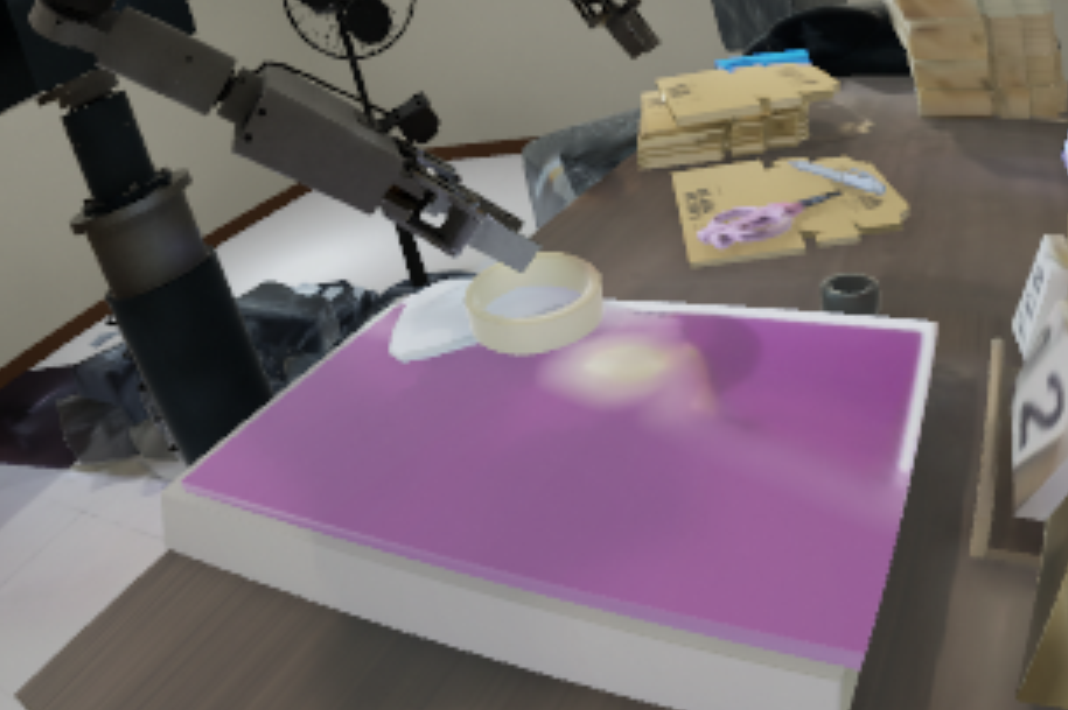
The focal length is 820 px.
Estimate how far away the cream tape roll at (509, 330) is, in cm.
53.1
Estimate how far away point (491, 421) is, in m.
0.459
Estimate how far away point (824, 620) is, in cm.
28.0
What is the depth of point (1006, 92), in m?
0.850
